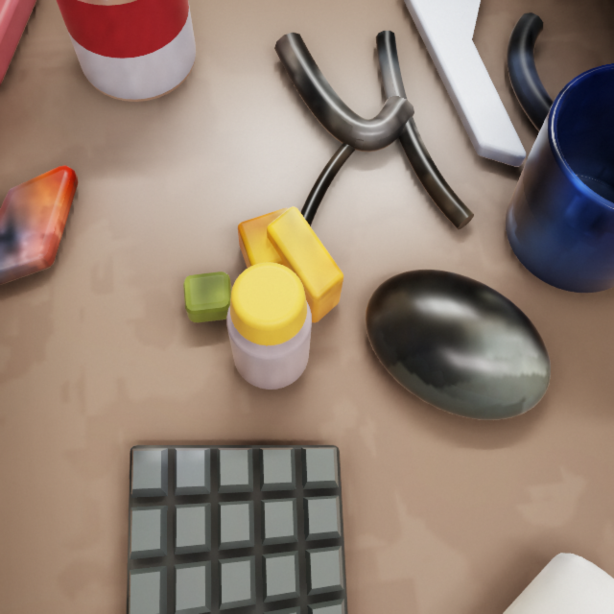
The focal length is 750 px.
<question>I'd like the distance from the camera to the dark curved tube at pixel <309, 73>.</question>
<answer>~42.6 cm</answer>
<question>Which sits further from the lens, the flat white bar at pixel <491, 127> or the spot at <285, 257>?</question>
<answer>the flat white bar at pixel <491, 127></answer>
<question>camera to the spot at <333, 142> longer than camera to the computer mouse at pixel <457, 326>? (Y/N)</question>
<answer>Y</answer>
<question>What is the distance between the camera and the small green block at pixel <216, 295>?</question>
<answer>~37.1 cm</answer>
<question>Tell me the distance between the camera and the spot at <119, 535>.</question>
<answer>~34.4 cm</answer>
